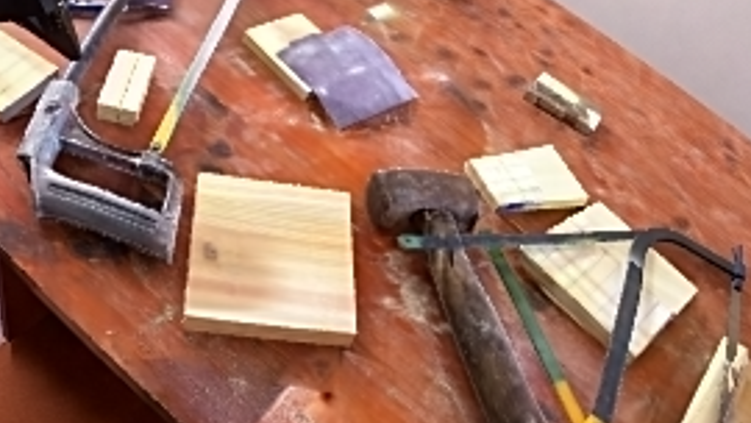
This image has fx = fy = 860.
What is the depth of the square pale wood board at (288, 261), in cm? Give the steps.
True span ≈ 12.2 cm
Edge pixels: (189, 251), (352, 268)
Apparent span = √((352 − 189)² + (268 − 251)²) = 164 px
Distance = focal length × true span / apparent span = 860 × 12.2 / 164 = 64.0 cm
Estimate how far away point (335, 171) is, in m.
0.733
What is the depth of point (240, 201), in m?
0.651
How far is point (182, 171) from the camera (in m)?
0.679
